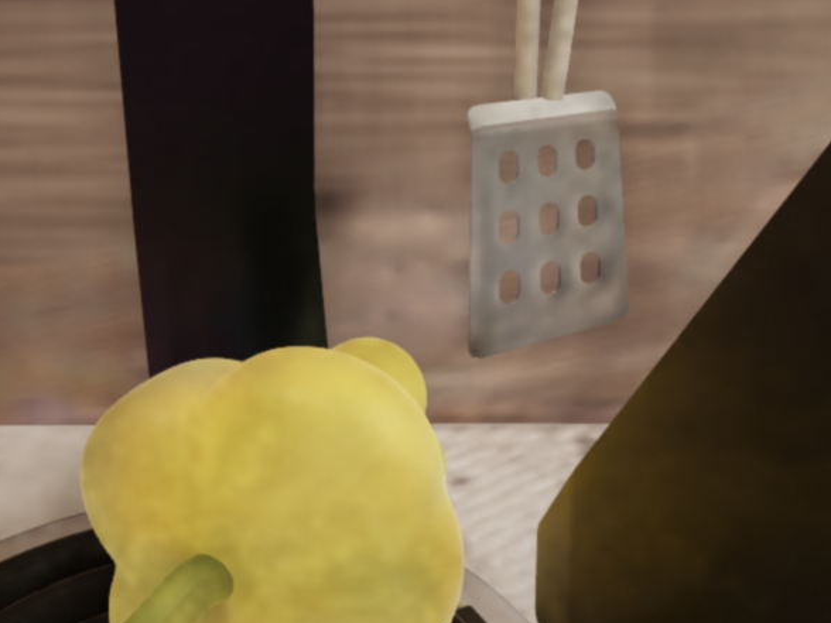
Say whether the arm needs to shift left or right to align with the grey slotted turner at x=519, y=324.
Right
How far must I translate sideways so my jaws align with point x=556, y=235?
Right by 50 mm
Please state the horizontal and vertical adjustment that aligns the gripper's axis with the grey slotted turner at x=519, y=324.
Right by 43 mm, then up by 20 mm
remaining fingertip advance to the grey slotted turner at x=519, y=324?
About 42 mm
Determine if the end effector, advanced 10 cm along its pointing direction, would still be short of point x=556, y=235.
No
